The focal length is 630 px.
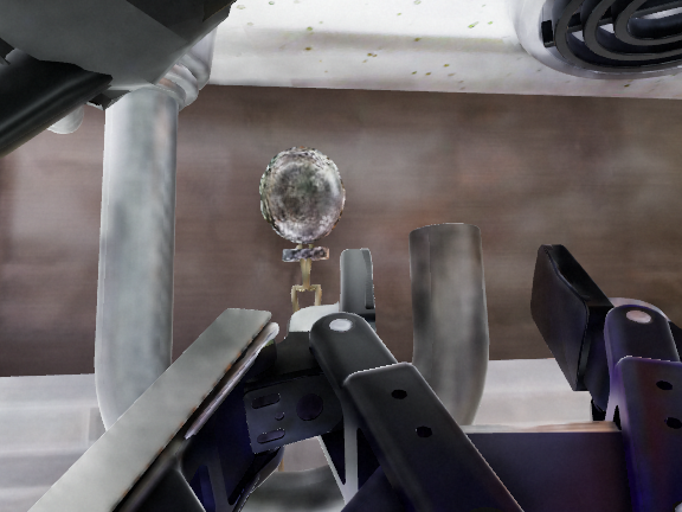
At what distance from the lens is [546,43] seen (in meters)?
0.262

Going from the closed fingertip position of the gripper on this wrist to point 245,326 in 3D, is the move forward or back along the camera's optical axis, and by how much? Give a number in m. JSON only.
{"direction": "back", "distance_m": 0.055}

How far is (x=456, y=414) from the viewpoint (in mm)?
149

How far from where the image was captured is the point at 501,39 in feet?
0.950

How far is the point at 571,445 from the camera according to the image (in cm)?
9.3

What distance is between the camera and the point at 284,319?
305mm

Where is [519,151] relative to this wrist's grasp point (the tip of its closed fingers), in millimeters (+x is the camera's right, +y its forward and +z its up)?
(67, 164, 61)

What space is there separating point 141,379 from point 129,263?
30 millimetres

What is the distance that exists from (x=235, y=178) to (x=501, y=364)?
0.519 feet

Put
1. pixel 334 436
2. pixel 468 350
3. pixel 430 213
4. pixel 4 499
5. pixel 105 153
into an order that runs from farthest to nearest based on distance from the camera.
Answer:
pixel 430 213 → pixel 4 499 → pixel 105 153 → pixel 468 350 → pixel 334 436

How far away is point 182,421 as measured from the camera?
0.092 meters

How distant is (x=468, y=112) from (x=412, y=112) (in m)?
0.031

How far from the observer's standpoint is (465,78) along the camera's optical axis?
0.325m

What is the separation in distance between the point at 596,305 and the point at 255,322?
72 mm

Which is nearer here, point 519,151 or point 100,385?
point 100,385

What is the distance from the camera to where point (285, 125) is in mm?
327

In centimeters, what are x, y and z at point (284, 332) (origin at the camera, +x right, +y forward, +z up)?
(-2.7, 30.4, -3.7)

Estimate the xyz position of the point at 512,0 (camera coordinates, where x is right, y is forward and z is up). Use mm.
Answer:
(70, 254, 105)

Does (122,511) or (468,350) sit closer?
(122,511)

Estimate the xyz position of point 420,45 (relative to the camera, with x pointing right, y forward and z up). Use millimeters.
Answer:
(38, 294, 99)

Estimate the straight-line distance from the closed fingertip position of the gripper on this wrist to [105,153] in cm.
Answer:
9.9

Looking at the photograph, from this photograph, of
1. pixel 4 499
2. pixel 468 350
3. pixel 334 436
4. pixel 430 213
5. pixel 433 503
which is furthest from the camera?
pixel 430 213

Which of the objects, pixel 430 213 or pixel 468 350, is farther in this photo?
pixel 430 213

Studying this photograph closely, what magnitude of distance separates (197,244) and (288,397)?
20.3cm

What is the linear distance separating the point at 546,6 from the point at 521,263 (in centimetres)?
12.6

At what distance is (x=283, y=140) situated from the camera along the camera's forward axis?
0.325 m

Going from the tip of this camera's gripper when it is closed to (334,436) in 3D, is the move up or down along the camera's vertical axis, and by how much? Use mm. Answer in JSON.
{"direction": "down", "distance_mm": 32}
